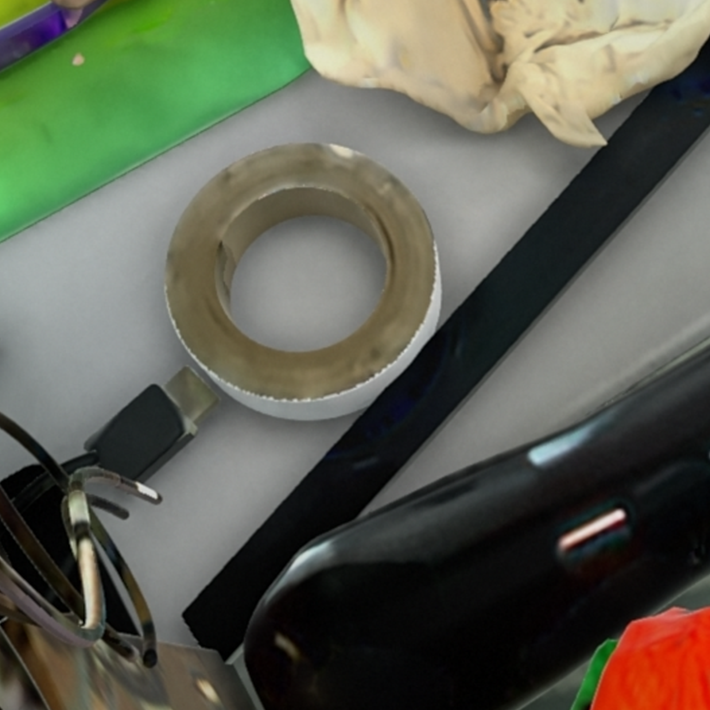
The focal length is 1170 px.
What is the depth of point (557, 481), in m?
0.207
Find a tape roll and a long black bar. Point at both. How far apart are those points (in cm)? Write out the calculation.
Tape roll: pixel (259, 197), depth ≈ 24.3 cm
Long black bar: pixel (421, 404), depth ≈ 23.6 cm
Difference in the image plane ≈ 5.4 cm
Depth difference = 24.3 − 23.6 = 0.7 cm
Distance = √(difference in the image plane² + depth difference²) = √(5.4² + 0.7²) = 5.4 cm
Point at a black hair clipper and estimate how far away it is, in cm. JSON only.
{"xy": [526, 571], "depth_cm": 19.9}
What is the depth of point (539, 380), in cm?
24.4
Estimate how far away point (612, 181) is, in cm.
25.0
